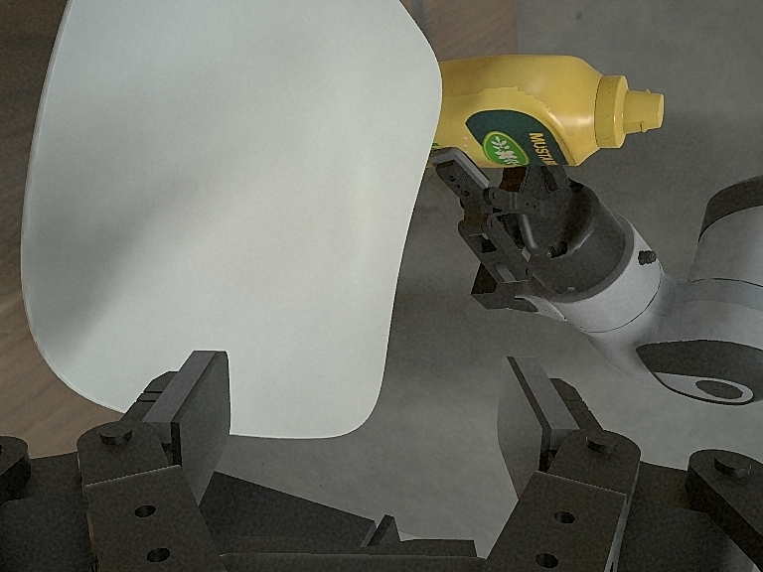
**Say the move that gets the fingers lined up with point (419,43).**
Right 24 mm, up 89 mm.

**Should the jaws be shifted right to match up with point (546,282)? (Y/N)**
Y.

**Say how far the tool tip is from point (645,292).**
420 mm.

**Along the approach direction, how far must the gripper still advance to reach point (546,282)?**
356 mm.

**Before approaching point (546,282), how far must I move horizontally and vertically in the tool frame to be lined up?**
Right 132 mm, down 75 mm.

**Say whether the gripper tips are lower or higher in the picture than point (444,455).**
Higher.

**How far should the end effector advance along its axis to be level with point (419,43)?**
220 mm.

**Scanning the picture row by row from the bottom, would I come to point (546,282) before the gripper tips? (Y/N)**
N.

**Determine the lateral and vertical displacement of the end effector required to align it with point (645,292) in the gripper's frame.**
Right 208 mm, down 82 mm.

